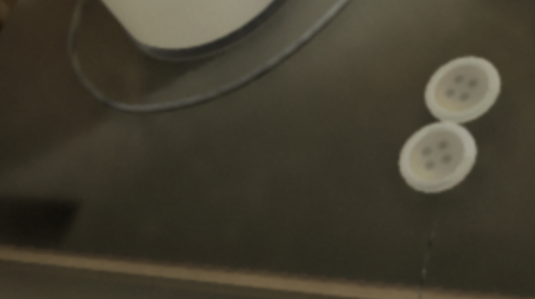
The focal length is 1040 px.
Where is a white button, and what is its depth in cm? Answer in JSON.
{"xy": [447, 166], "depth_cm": 20.0}
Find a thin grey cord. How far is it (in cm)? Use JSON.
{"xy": [265, 68], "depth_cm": 23.5}
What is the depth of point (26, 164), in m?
0.253
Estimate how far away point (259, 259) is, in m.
0.208
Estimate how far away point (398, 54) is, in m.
0.223
